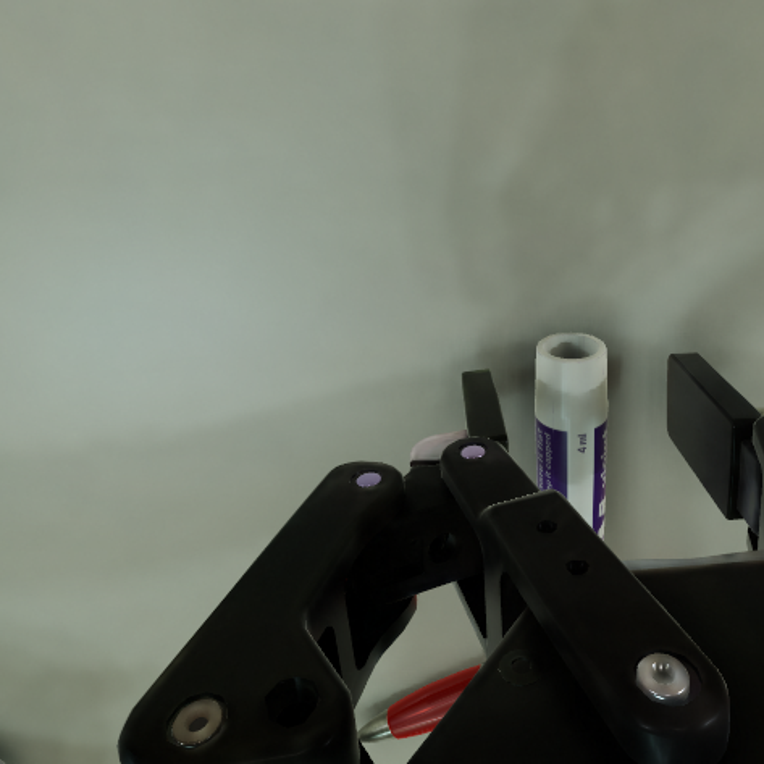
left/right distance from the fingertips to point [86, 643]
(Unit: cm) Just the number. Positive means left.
14.5
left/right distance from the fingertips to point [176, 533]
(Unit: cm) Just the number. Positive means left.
10.9
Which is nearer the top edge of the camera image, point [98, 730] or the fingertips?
the fingertips
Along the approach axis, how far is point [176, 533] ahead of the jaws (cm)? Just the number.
1.6
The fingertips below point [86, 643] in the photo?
no
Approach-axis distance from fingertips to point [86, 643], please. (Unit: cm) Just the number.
2.5
